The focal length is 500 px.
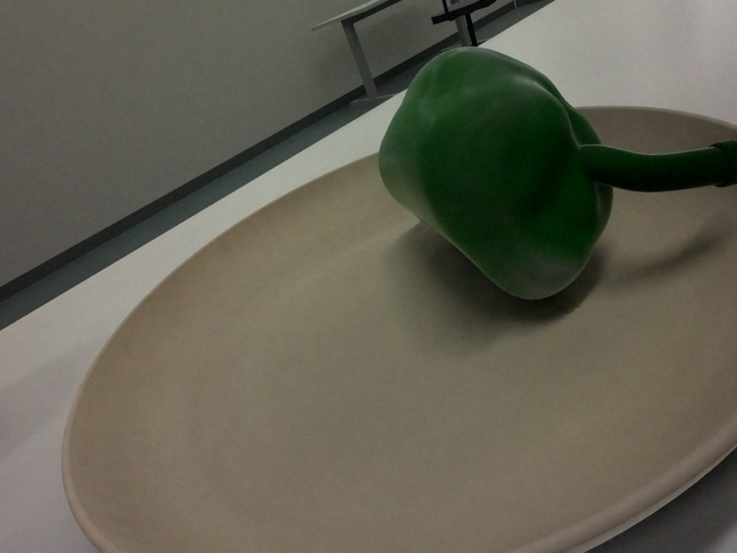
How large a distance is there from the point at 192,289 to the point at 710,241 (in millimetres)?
197

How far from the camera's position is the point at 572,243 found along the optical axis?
13.9cm

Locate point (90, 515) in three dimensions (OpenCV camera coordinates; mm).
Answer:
(-62, 54, 113)

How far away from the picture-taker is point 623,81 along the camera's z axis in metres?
0.311

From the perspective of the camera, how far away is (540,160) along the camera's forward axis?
130mm

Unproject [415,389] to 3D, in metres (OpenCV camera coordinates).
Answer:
(0.014, 0.033, 0.145)

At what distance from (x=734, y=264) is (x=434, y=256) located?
3.96 inches

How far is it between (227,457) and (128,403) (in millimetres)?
47

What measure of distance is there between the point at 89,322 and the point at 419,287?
0.726 ft

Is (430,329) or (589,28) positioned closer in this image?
(430,329)

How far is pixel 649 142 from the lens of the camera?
0.184 m

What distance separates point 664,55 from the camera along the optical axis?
12.77 inches

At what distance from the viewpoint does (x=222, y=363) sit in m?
0.196

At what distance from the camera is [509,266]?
0.455 ft

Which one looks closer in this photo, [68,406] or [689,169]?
[689,169]

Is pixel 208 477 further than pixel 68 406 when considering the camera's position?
No

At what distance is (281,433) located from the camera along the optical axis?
0.150 m

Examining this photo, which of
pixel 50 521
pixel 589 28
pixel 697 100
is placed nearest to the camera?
pixel 50 521

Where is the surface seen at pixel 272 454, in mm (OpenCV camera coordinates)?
(-28, 51, 144)

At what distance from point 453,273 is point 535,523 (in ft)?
0.343

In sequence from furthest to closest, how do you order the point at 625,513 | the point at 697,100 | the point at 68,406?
1. the point at 697,100
2. the point at 68,406
3. the point at 625,513

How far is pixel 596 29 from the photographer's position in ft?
1.477

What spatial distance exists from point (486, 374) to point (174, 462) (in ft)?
0.318
